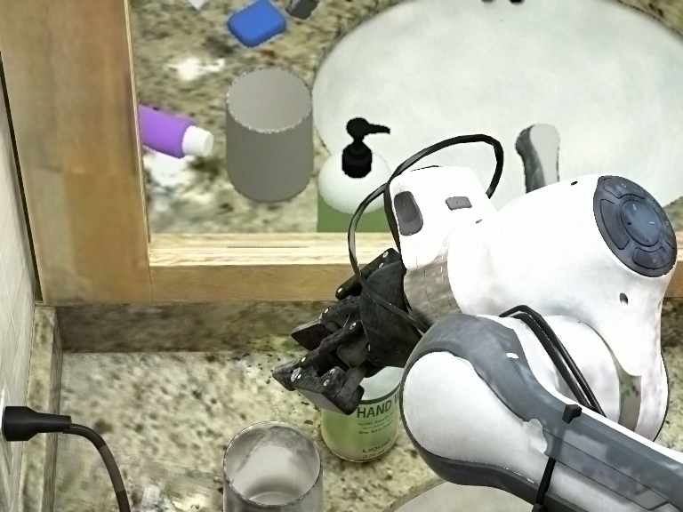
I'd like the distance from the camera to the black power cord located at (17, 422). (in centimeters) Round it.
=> 142
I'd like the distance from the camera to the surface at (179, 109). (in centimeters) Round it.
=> 149
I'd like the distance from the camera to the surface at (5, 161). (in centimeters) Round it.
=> 150
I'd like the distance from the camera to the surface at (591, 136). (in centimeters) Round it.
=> 153
